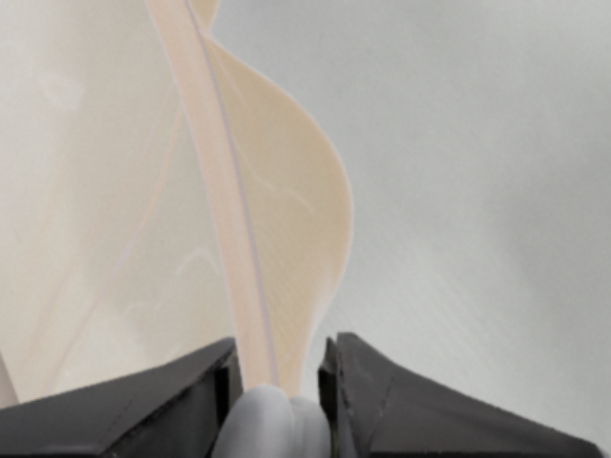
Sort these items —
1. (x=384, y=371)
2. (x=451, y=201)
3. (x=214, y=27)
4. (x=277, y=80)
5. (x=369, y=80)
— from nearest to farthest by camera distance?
(x=384, y=371) < (x=451, y=201) < (x=369, y=80) < (x=277, y=80) < (x=214, y=27)

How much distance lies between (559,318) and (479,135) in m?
0.058

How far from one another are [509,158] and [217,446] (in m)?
0.154

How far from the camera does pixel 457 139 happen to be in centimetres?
23.5

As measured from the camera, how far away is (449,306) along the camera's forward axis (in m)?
0.248

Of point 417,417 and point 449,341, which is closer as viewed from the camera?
point 417,417

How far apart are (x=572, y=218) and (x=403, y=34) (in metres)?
0.083

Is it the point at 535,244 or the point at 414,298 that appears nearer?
the point at 535,244

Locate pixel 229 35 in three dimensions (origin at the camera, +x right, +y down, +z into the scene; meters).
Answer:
(-0.032, -0.083, 0.328)

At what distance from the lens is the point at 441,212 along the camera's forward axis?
24.5cm

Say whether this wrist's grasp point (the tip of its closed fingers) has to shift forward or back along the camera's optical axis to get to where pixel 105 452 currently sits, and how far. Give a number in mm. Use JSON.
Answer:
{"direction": "back", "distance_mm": 75}

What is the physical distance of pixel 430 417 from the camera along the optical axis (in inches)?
2.62

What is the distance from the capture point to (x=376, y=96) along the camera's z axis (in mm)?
261

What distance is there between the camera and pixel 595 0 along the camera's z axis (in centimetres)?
19.2

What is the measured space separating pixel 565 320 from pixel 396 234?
0.069 metres

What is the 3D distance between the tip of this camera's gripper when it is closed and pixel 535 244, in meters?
0.112

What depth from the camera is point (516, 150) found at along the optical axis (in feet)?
0.715

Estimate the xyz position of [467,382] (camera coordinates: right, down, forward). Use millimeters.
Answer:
(52, 50, 247)

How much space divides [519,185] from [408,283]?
0.060m

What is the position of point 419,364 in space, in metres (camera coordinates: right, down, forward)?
(0.039, 0.047, 0.264)

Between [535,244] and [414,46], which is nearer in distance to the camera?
[535,244]

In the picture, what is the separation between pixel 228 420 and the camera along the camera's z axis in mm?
91

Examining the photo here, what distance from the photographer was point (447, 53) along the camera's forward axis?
0.764 feet

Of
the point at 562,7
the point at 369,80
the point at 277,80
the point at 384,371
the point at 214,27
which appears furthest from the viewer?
the point at 214,27

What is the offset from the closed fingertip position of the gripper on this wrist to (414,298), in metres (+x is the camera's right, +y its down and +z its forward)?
(0.040, -0.001, 0.130)

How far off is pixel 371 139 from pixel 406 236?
3.6 cm

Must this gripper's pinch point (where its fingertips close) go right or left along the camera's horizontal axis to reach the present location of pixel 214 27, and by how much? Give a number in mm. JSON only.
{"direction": "left", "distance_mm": 37}
